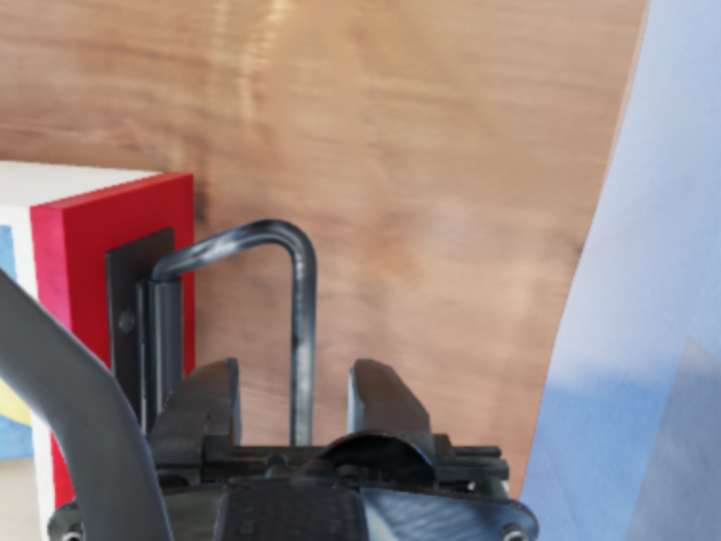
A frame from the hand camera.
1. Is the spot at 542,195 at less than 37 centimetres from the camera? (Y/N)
Y
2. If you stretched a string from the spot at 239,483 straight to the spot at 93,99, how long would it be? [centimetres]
17.8 centimetres
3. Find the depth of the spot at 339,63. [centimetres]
24.4 centimetres
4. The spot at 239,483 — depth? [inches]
5.5 inches
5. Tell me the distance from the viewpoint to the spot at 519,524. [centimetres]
14.5 centimetres
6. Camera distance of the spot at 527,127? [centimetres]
23.8 centimetres
